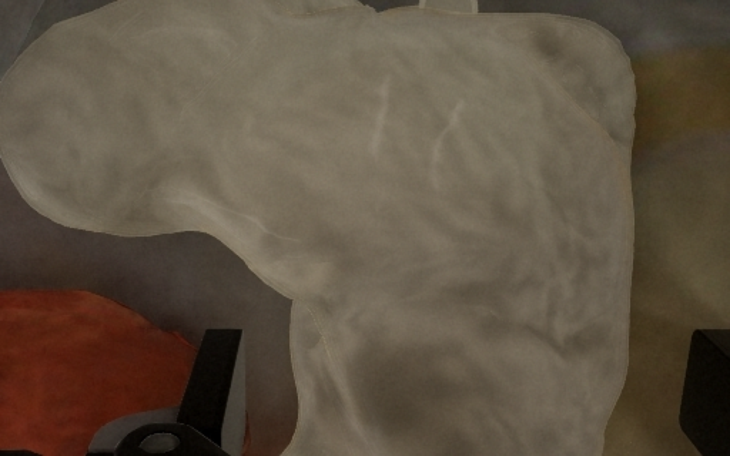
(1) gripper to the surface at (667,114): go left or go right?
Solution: right
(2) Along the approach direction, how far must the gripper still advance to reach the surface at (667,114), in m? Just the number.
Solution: 0.029
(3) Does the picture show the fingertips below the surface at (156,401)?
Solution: no
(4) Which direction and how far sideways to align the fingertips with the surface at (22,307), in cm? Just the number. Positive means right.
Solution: -8.9
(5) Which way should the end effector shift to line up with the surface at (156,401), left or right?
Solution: left
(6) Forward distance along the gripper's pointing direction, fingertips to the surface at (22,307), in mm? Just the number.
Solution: 6
